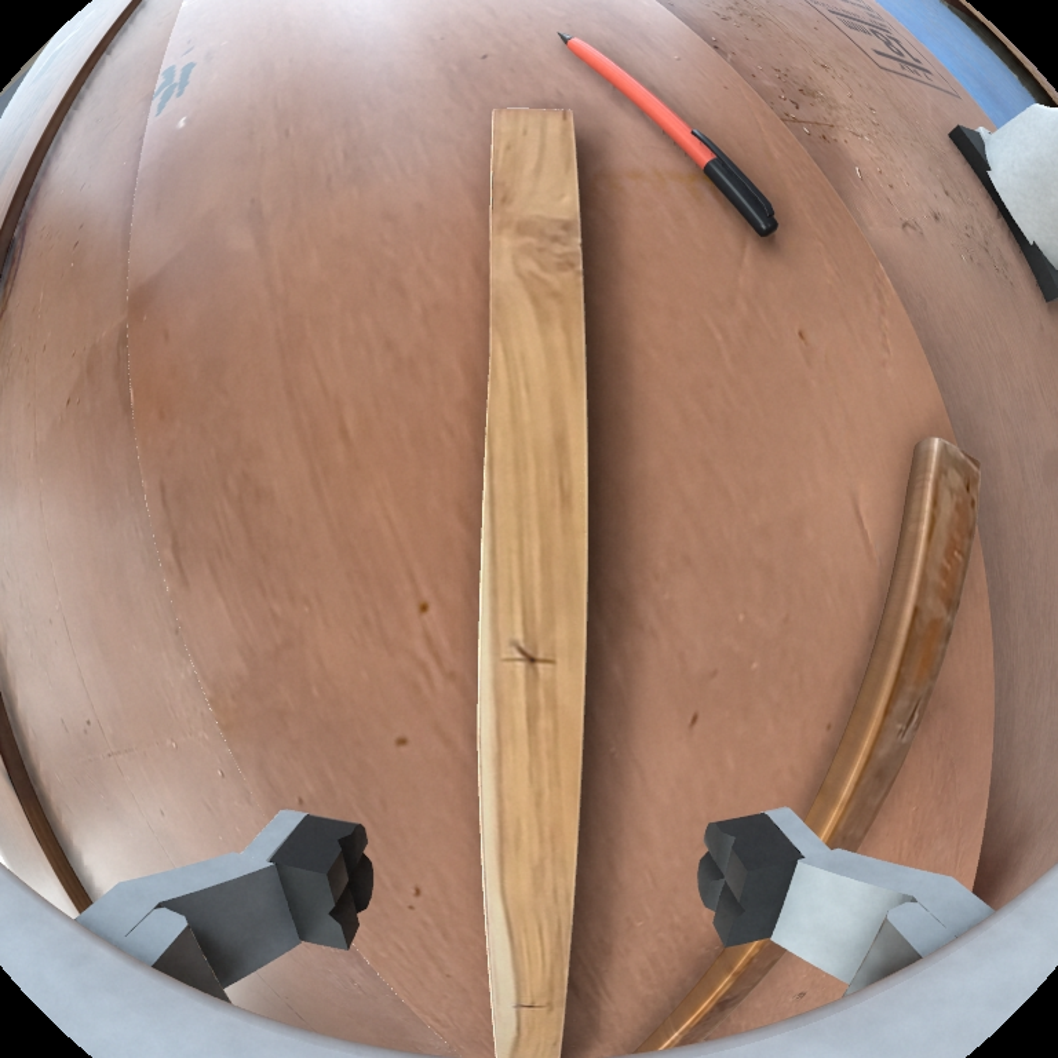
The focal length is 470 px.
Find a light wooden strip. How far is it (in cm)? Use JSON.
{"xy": [540, 256], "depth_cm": 12.3}
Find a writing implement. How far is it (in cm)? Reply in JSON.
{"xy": [712, 157], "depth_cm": 12.8}
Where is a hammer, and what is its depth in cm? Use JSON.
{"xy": [875, 752], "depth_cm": 11.4}
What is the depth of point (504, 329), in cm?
12.3
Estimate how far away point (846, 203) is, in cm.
18.0
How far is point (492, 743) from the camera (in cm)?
12.0
